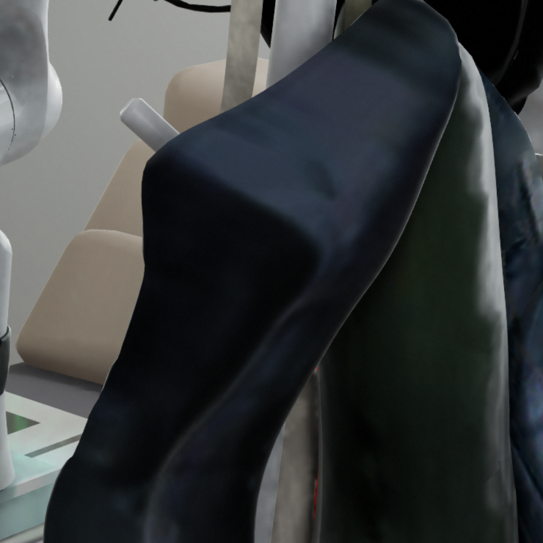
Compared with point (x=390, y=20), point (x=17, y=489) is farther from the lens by 3 feet.
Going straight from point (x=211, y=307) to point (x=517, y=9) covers 1 foot.
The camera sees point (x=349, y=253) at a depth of 6 feet.
